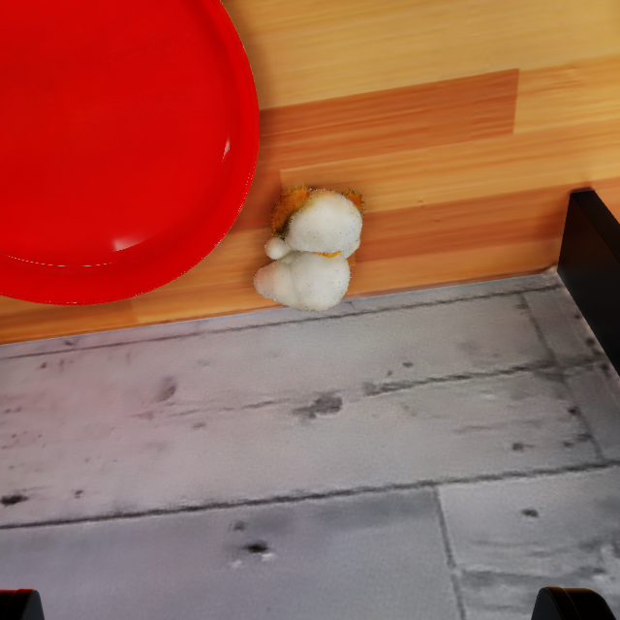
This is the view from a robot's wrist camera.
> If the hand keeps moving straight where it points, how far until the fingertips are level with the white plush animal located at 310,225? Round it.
Approximately 20 centimeters
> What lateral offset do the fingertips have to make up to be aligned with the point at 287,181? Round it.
Right 1 centimeter
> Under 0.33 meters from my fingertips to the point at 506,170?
Yes
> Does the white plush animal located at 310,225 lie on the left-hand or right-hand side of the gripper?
Right
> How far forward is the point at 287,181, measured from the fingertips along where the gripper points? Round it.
Approximately 23 centimeters
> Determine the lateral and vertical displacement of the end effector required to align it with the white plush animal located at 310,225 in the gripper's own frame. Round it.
Right 2 centimeters and down 1 centimeter
